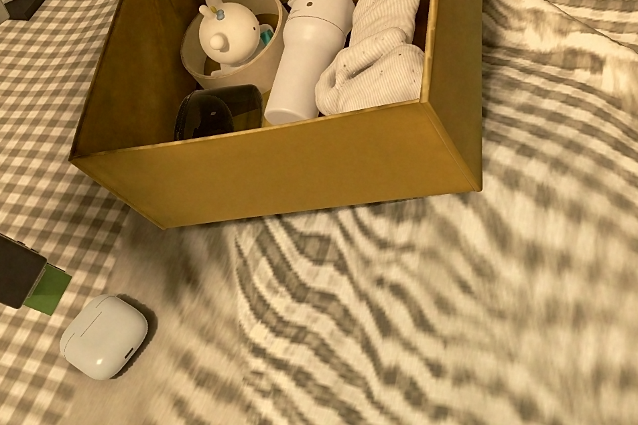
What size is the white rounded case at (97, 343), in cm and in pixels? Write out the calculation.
Physical span ≈ 5.0 cm
Endpoints: (79, 369), (128, 303)
Span in the image = √((128 − 79)² + (369 − 303)²) = 82 px
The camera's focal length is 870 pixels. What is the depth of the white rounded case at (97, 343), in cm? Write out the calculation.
Depth = focal length × physical span ÷ span in the image = 870 × 5.0 ÷ 82 = 53.0 cm
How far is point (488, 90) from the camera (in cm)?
56.9
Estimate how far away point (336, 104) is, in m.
0.524
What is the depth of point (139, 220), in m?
0.637
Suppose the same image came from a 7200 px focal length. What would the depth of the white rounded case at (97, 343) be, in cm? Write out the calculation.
Depth = focal length × physical span ÷ span in the image = 7200 × 5.0 ÷ 82 = 439.0 cm
